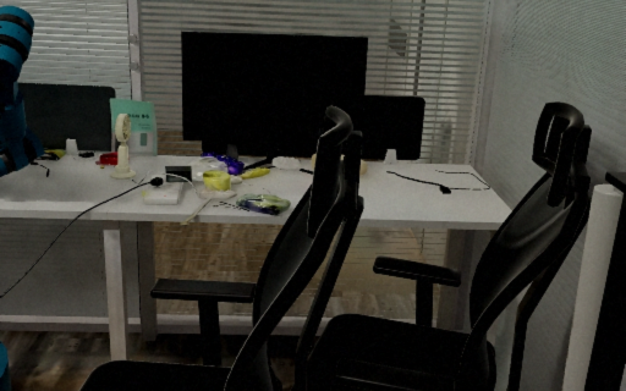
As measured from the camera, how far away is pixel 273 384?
1.68 metres

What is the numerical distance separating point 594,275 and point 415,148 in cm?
167.0

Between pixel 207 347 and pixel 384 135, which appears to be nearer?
pixel 207 347

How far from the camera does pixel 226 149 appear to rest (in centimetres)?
253.8

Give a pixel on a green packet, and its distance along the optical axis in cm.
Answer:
[265,204], 202.7 cm

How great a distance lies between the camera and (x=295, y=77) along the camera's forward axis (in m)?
2.36

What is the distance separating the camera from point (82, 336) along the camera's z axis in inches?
108.60

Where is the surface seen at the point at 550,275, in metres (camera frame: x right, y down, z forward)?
(0.558, 0.188, 1.629)

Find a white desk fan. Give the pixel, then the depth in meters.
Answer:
[120, 127], 2.200 meters

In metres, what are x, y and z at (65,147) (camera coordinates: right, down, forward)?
(-0.895, -0.175, 2.510)

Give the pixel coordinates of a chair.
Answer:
[440, 354]

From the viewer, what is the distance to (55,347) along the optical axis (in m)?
2.67

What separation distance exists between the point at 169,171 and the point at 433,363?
3.218 feet

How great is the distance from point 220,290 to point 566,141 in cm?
90.1

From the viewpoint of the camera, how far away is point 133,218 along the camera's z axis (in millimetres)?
1997

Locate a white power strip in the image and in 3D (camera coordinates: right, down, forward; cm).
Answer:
[153, 192], at (-48.0, -0.9, 208.9)

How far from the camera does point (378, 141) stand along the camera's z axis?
2552mm

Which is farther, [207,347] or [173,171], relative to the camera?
[173,171]

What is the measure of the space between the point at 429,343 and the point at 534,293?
405 mm

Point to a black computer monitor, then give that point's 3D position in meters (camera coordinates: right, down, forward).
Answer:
(236, 81), at (-0.258, -0.386, 2.344)

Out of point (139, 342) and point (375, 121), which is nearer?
point (375, 121)

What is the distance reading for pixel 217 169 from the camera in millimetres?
2323

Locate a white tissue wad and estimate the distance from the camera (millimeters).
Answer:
(285,161), 2449 millimeters
